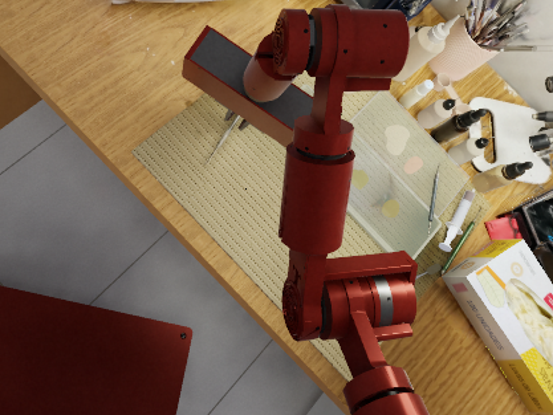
Depth of the white lamp stand seen at [509, 146] minus depth of the surface at [208, 159]? Use inches. roughly 7.2 inches
I need to know: is the surface at [316, 273] over 10 inches from the camera? yes
quick check: the surface at [3, 411] or the surface at [240, 312] closer to cam? the surface at [3, 411]
What depth would a depth sensor at the camera report for the surface at [202, 187]? Use inches. roughly 28.2 inches
